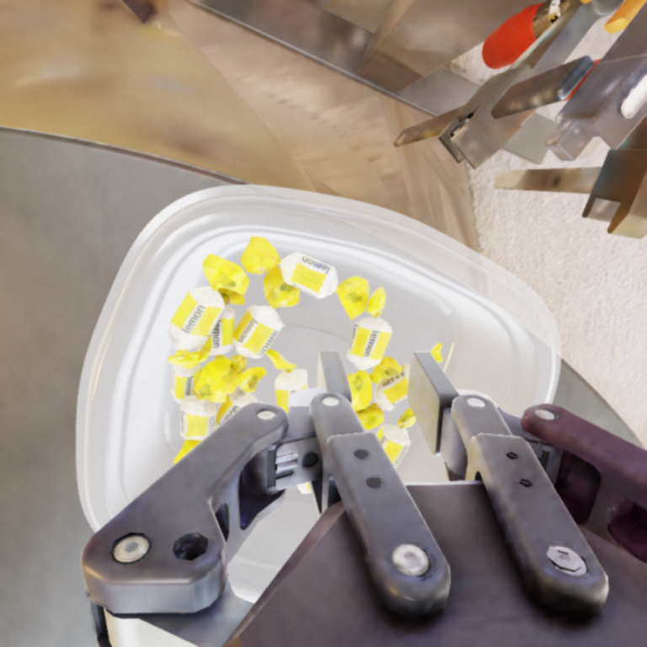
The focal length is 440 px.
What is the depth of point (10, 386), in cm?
21.4
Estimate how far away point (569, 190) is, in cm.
33.0
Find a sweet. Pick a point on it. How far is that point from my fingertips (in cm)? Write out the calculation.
Where the fingertips would meet: at (373, 373), depth ~ 17.2 cm
Sweet: at (362, 350), depth ~ 20.0 cm
Forward = object depth - fingertip depth = 20.0 - 17.2 = 2.8 cm
Right of the fingertips ~ -0.2 cm
Down from the fingertips ~ -0.7 cm
Total distance = sqrt(forward**2 + right**2 + down**2) = sqrt(2.8**2 + (-0.2)**2 + (-0.7)**2) = 2.9 cm
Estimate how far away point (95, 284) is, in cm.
20.0
